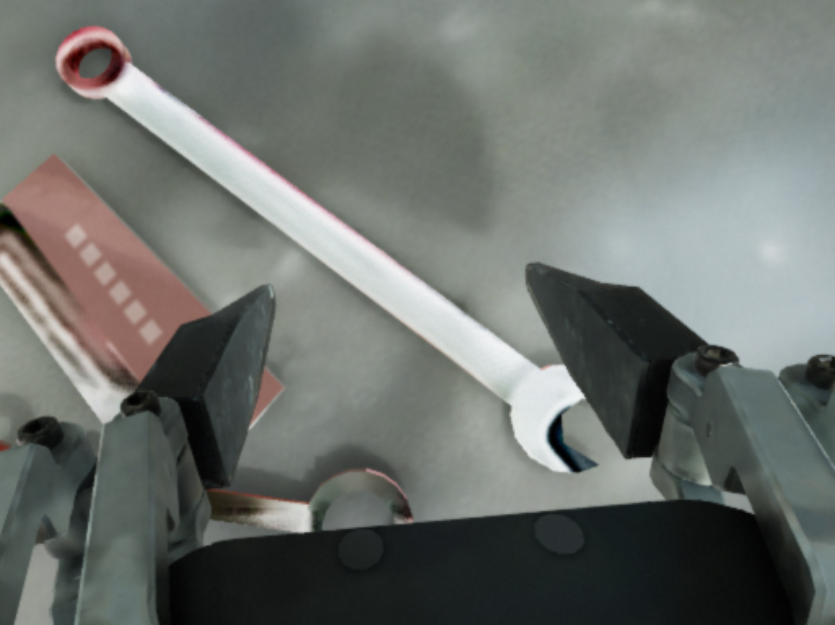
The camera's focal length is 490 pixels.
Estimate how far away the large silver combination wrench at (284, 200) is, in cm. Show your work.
True size ~ 20.7 cm
Endpoints: (74, 31), (561, 422)
Size in the image = sqrt((561 - 74)**2 + (422 - 31)**2) = 625 px
Depth = focal length * true size / size in the image = 490 * 20.7 / 625 = 16.2 cm
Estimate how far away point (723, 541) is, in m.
0.05
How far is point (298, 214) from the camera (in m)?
0.16
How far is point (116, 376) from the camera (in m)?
0.15
